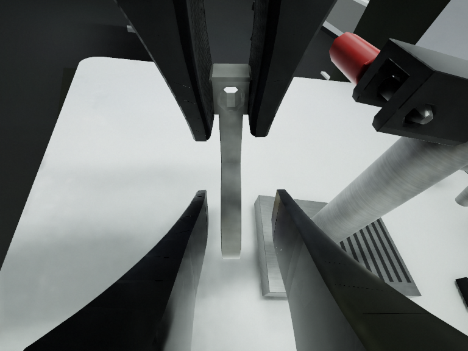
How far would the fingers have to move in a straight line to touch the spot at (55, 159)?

203 mm

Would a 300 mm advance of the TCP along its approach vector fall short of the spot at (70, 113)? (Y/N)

N

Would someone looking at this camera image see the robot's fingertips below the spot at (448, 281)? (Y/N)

N

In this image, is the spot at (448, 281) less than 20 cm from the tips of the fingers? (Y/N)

N

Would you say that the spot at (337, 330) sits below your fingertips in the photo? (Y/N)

Y

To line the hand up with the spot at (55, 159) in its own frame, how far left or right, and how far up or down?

175 mm left, then 26 mm down

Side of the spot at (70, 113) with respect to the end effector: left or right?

left

